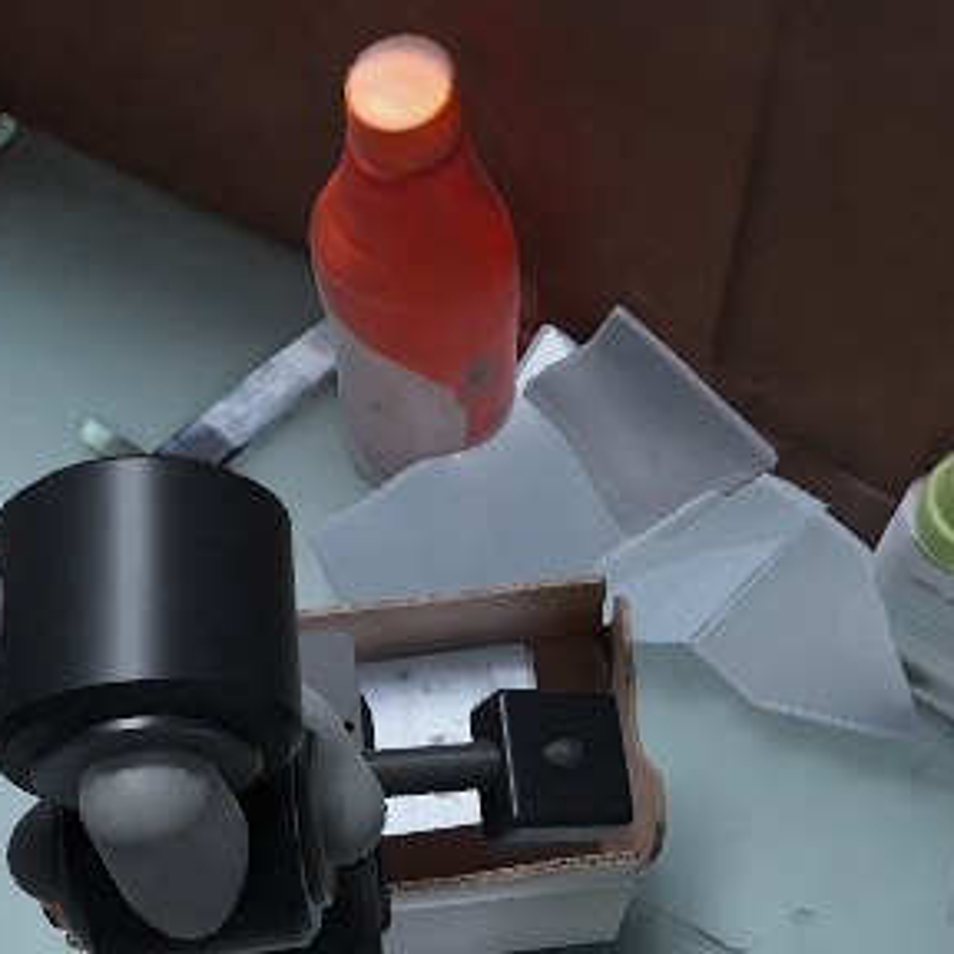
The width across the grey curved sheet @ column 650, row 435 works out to 9 cm.
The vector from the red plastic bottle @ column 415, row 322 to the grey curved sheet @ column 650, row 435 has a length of 15 cm.
